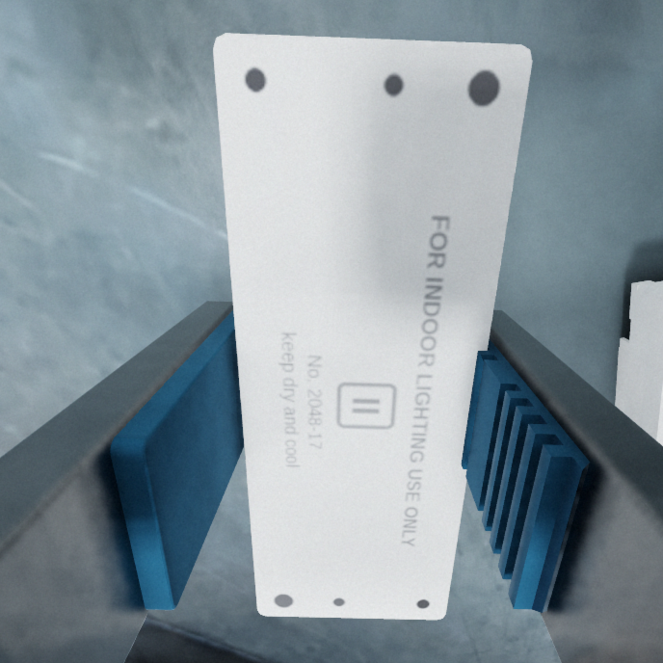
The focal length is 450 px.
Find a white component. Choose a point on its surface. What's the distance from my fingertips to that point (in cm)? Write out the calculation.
Where the fingertips would meet: pixel (353, 363), depth ~ 8.7 cm
White component: pixel (331, 187), depth ~ 5.8 cm
Ahead = object depth - fingertip depth = 5.8 - 8.7 = -2.9 cm
Right of the fingertips ~ -0.3 cm
Down from the fingertips ~ -2.2 cm
Straight-line distance = sqrt(ahead**2 + right**2 + down**2) = sqrt((-2.9)**2 + (-0.3)**2 + (-2.2)**2) = 3.7 cm
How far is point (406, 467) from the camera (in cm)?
7.5
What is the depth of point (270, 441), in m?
0.073
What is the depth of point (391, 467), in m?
0.075
